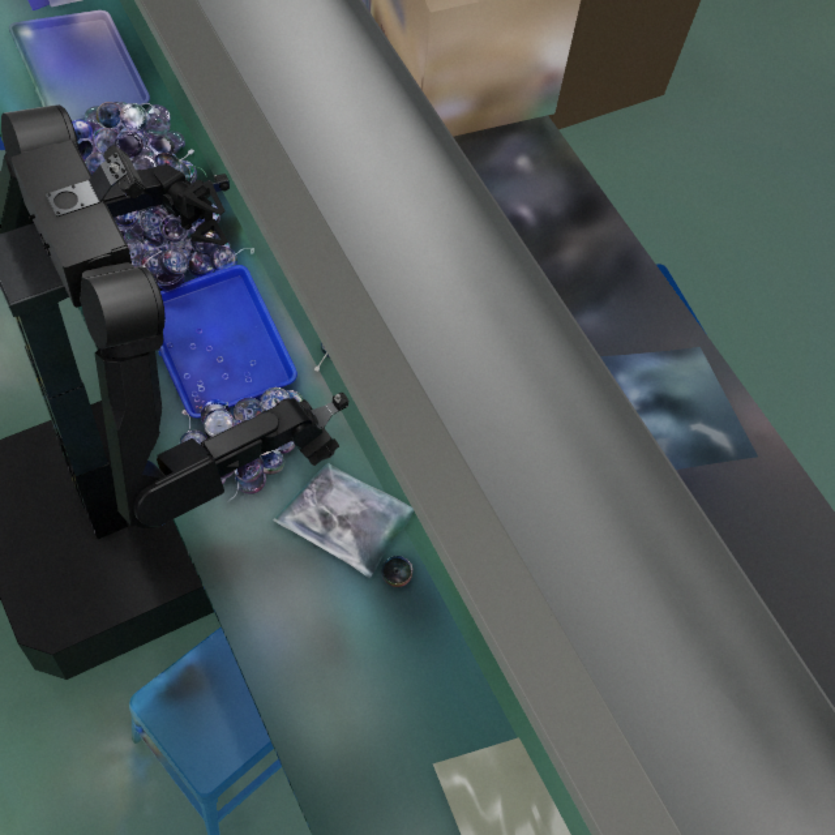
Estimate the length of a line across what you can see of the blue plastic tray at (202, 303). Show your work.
Real size ≈ 26.0 cm
Opposite edges: (164, 362), (272, 318)
Apparent size = sqrt((272 - 164)^2 + (362 - 318)^2) = 117 px
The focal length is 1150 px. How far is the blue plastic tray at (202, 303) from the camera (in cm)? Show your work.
Depth = focal length * real size / apparent size = 1150 * 26.0 / 117 = 255.6 cm
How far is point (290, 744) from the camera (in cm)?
219.3
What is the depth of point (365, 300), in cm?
129.9
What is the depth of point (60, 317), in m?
2.089
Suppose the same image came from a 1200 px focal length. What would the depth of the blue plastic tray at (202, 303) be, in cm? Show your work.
Depth = focal length * real size / apparent size = 1200 * 26.0 / 117 = 266.7 cm
